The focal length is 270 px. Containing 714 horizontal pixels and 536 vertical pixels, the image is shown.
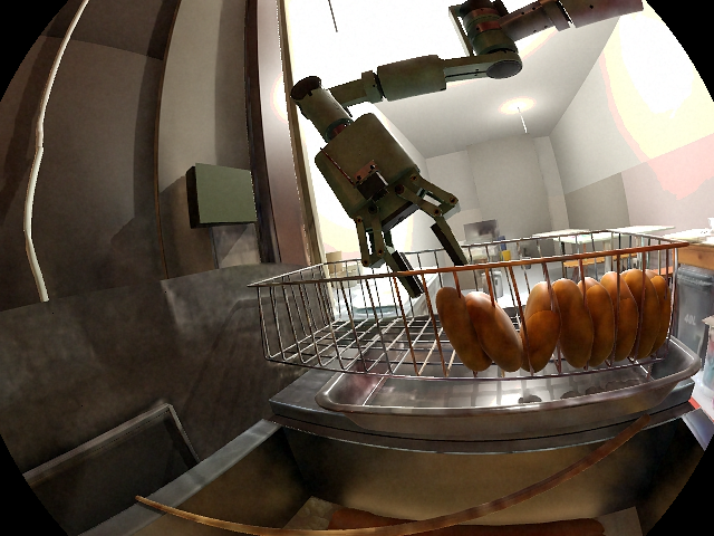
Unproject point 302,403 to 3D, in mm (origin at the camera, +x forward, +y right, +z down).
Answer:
(309, -68, 171)

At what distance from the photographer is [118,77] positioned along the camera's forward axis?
282 millimetres

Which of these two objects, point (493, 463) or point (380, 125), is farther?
point (380, 125)

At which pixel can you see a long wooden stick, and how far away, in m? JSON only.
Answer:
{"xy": [469, 513], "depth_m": 0.120}

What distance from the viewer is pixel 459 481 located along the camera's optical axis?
196mm

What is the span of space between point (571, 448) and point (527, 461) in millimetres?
43

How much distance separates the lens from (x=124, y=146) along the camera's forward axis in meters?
0.324

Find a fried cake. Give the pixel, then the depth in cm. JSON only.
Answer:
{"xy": [479, 362], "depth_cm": 20.5}

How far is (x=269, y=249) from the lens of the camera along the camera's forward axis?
1.986ft

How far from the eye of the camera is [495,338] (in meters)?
0.190

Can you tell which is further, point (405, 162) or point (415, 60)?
point (415, 60)

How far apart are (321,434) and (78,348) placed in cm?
29.5

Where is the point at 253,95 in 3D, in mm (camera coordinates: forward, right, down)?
(573, -269, -450)

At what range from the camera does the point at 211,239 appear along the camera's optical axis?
476 mm

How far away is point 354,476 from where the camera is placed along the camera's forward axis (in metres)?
0.252

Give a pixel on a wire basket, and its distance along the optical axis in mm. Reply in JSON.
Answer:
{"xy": [412, 273], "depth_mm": 244}

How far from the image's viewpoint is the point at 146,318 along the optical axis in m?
0.249

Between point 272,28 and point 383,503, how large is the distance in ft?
3.874

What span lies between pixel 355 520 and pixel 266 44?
1086 mm

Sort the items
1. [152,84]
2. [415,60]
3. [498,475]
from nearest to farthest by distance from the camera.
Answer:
1. [498,475]
2. [415,60]
3. [152,84]
